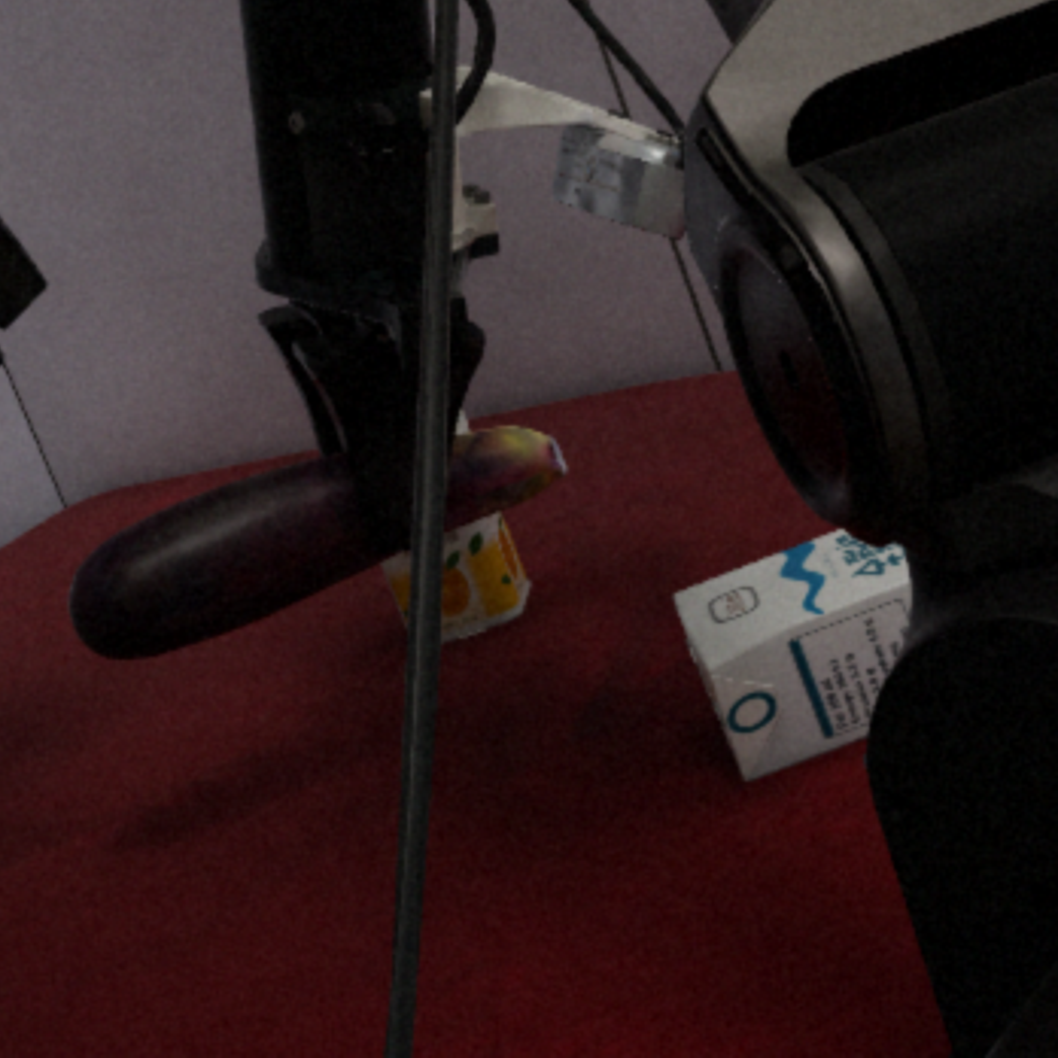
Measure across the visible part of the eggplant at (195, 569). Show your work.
Actual size: about 9.3 cm
Edges: (72, 619), (358, 505)
Size in pixels = sqrt((358 - 72)^2 + (619 - 505)^2) = 308 px
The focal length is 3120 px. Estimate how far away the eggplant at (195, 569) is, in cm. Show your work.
Depth = focal length * actual size / size in pixels = 3120 * 9.3 / 308 = 94.2 cm
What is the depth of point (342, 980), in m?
0.845
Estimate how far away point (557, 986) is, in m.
0.791
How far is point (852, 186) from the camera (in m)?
0.481
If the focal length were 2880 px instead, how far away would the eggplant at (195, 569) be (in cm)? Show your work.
Depth = focal length * actual size / size in pixels = 2880 * 9.3 / 308 = 87.0 cm
